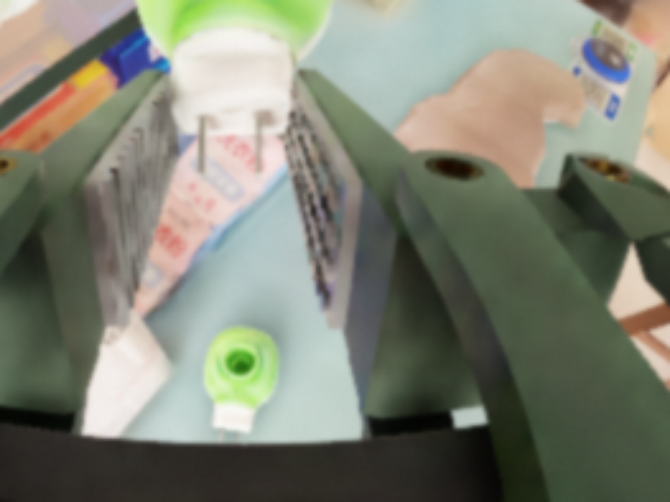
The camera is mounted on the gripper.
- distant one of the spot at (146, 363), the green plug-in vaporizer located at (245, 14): the spot at (146, 363)
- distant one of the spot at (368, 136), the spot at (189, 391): the spot at (189, 391)
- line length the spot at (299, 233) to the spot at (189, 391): 16.4 centimetres
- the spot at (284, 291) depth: 42.1 centimetres
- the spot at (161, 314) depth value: 39.5 centimetres
